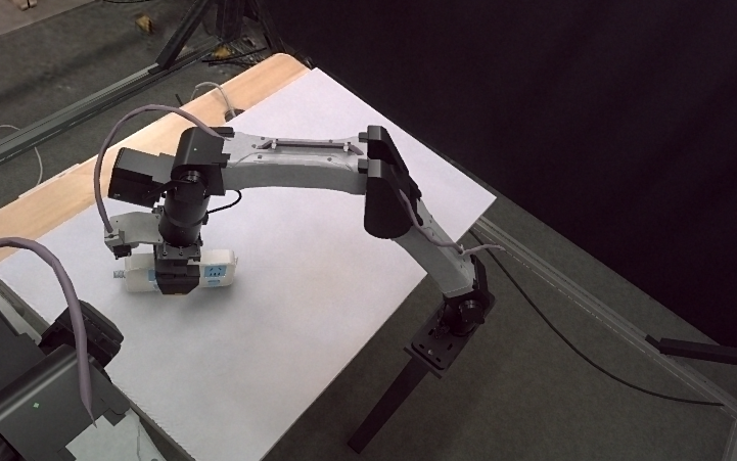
Please tell me the depth of the spot at [706, 281] as seen from the camera. Round it. Tell me briefly.
Answer:
It's roughly 2.1 meters from the lens.
Of the spot at [177, 238] and the spot at [578, 130], which sits deeper in the scene? Tell me briefly.
Answer:
Farther: the spot at [578, 130]
Can you measure the spot at [643, 184] to the spot at [578, 130]? Round it. Tell me briefly.
Answer:
It comes to 0.3 meters.
how far the spot at [177, 238] from the spot at [603, 219]
Round it. Tell me briefly.
Answer:
1.7 meters
Looking at this photo, what's the depth of the spot at [582, 179]? Round it. Tell me briefly.
Answer:
I'd estimate 2.1 meters.
How far back from the lens is the spot at [643, 184]? Round it. Tell me briefly.
Answer:
Its depth is about 2.0 meters.
From the camera, how far is the spot at [609, 16]? Round it. Tell me briefly.
Answer:
Maybe 1.8 meters.
what's the real distance the spot at [609, 16] to the spot at [582, 179]
Round it. Tell me briefly.
Answer:
Around 0.5 meters, point to point.
